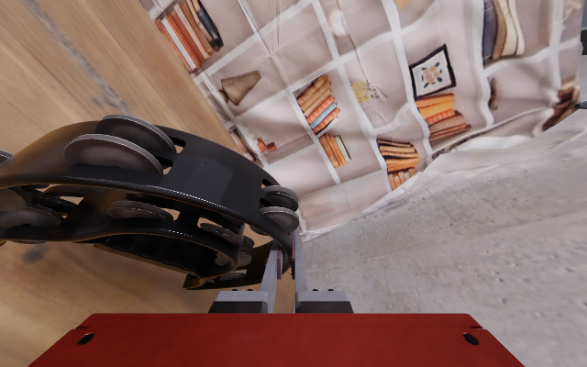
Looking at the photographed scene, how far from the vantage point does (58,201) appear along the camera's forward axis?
13.6cm

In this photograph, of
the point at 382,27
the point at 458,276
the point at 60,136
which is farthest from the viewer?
the point at 382,27

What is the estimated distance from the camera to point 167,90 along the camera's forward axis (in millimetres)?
431

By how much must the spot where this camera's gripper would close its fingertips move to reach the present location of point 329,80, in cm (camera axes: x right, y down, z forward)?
(10.9, -34.6, 32.9)

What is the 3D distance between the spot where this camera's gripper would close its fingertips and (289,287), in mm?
461

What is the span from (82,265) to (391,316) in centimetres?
32.3

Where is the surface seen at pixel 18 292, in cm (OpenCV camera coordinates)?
(-26.2, 10.4, 17.2)

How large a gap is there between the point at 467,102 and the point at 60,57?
0.876 m

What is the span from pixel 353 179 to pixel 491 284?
1.328 ft

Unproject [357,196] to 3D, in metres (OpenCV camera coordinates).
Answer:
(0.240, 0.050, 0.677)

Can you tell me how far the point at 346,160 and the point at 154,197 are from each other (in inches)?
22.73

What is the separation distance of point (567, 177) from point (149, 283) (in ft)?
3.181

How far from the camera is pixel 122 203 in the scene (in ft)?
0.365

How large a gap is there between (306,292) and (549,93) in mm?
835

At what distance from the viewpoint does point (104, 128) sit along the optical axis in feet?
0.298

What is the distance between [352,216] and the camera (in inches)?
29.64

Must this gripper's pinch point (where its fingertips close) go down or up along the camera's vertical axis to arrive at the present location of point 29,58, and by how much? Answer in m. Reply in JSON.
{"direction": "up", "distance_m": 0.218}

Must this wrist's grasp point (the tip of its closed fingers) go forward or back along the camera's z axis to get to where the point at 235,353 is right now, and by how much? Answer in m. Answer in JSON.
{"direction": "back", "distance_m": 0.124}

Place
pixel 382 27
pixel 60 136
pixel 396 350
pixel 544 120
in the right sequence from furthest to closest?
pixel 544 120 → pixel 382 27 → pixel 60 136 → pixel 396 350

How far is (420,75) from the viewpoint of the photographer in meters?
0.494

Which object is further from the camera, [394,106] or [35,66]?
[394,106]

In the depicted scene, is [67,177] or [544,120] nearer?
[67,177]

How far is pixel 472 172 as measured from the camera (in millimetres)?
645

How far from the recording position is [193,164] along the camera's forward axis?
0.101m

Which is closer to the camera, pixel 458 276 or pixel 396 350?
pixel 396 350

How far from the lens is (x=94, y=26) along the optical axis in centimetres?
33.6

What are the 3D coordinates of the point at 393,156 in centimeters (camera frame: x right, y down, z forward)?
(33.9, -9.1, 60.9)
